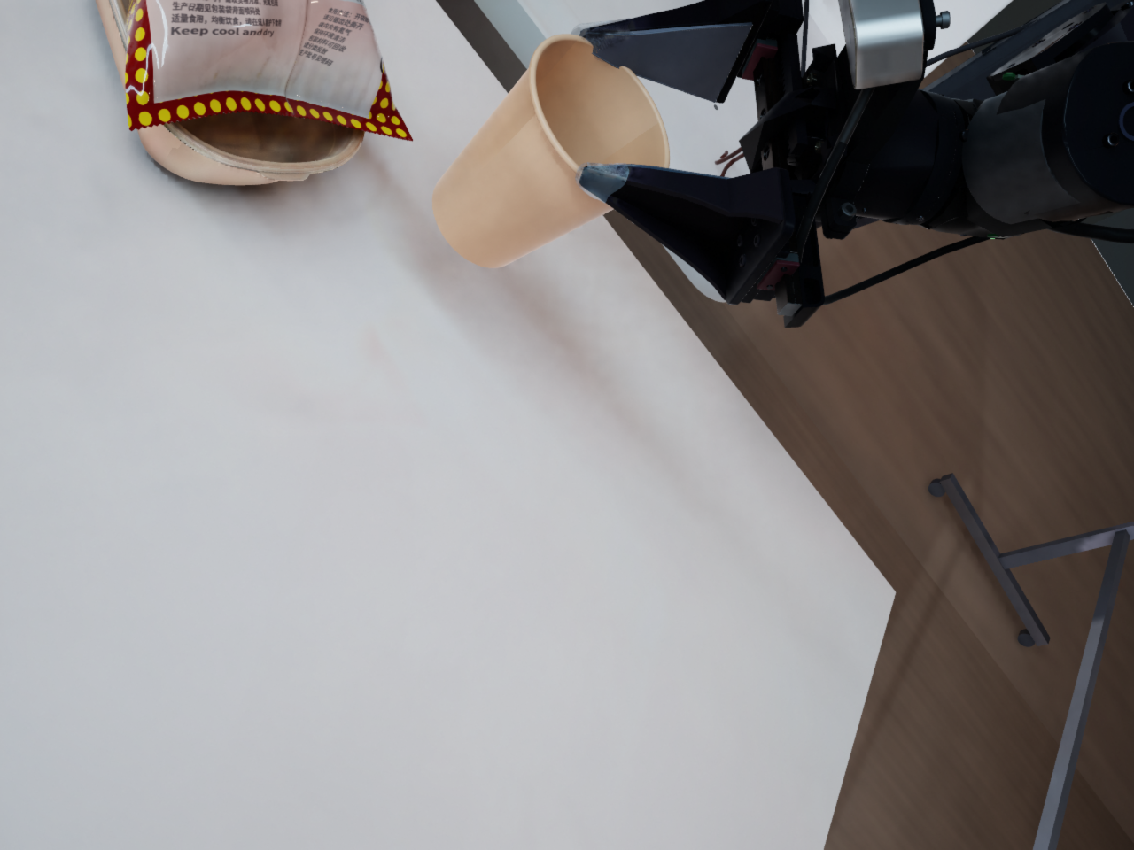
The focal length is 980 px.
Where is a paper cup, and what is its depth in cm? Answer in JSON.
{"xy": [594, 110], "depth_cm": 44.9}
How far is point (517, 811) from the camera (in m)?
0.473
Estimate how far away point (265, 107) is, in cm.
42.8
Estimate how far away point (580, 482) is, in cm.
57.4
